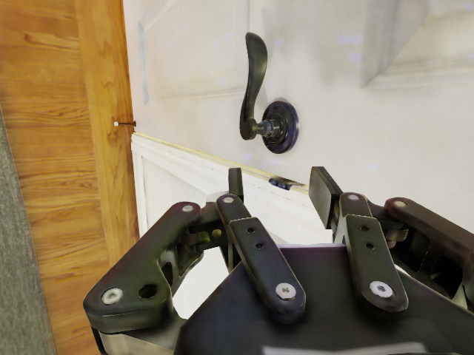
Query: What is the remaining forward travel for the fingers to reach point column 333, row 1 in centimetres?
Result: ~13.9 centimeters
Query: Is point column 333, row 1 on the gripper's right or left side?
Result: right
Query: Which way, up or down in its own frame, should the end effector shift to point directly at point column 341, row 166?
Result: down
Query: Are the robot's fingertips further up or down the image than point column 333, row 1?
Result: down
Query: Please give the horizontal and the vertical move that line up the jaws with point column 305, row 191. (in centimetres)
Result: 5.8 centimeters right and 7.3 centimeters down
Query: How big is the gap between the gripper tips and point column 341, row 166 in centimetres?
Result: ~12.2 centimeters
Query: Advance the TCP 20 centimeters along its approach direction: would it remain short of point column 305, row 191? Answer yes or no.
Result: no
